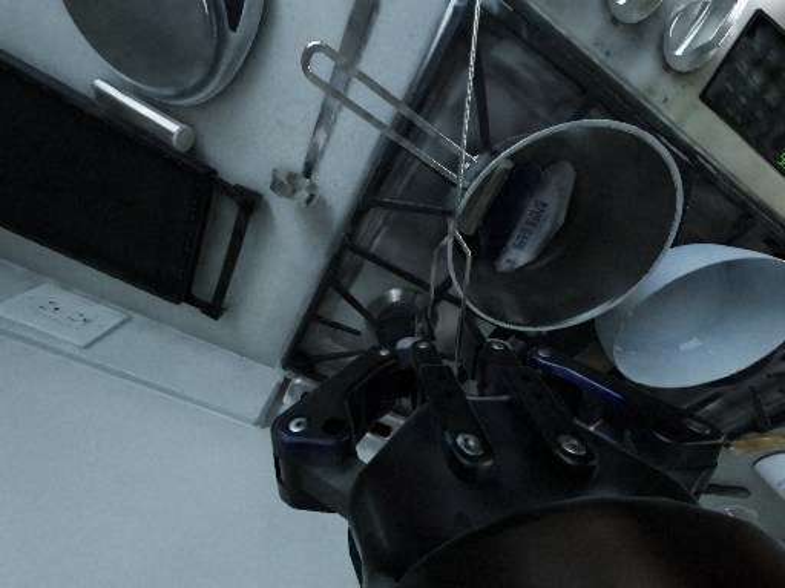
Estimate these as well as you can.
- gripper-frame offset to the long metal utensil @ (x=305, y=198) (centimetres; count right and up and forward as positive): [-12.4, 7.7, 18.1]
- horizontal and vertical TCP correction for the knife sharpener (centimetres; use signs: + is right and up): [11.5, 4.9]
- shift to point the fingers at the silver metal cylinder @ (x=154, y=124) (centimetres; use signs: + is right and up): [-28.6, 15.3]
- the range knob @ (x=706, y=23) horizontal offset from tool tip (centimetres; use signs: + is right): 23.9
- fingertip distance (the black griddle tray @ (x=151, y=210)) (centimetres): 40.9
